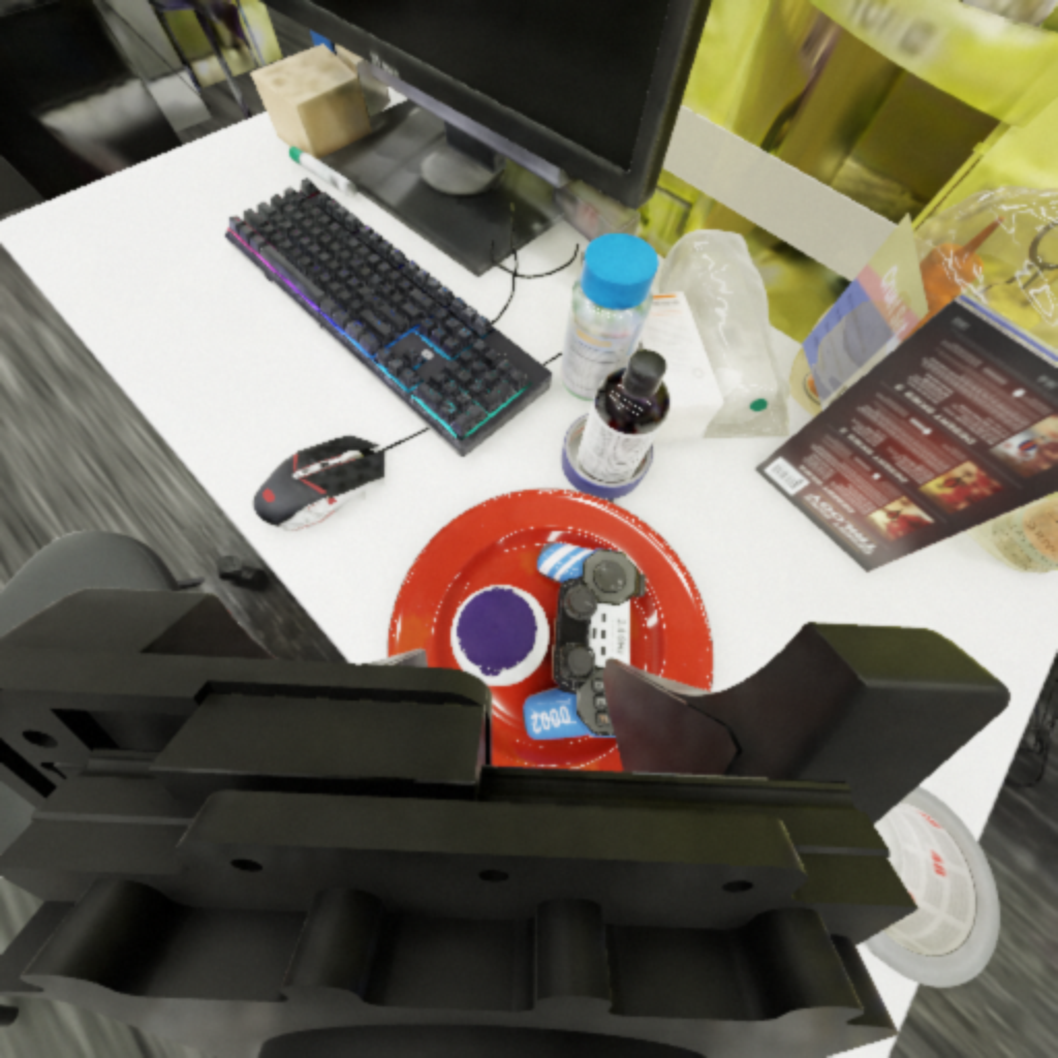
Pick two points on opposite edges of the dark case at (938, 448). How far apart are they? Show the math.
Physical span ~ 13.8 cm
Endpoints: (871, 370), (996, 516)
Apparent span = sqrt((996 - 871)**2 + (516 - 370)**2) = 192 px
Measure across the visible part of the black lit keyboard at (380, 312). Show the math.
Physical span ~ 13.0 cm
Endpoints: (345, 351), (421, 268)
Apparent span = sqrt((421 - 345)**2 + (351 - 268)**2) = 113 px
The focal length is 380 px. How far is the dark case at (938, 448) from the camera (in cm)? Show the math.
Depth = focal length * physical span / apparent span = 380 * 13.8 / 192 = 27.3 cm
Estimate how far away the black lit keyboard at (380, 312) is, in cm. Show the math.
Depth = focal length * physical span / apparent span = 380 * 13.0 / 113 = 43.7 cm
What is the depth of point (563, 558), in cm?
32.2
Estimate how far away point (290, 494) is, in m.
0.332
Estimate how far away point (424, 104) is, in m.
0.526
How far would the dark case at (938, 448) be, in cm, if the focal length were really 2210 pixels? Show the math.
Depth = focal length * physical span / apparent span = 2210 * 13.8 / 192 = 158.8 cm
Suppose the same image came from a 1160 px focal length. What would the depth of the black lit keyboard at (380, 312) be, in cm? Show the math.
Depth = focal length * physical span / apparent span = 1160 * 13.0 / 113 = 133.5 cm
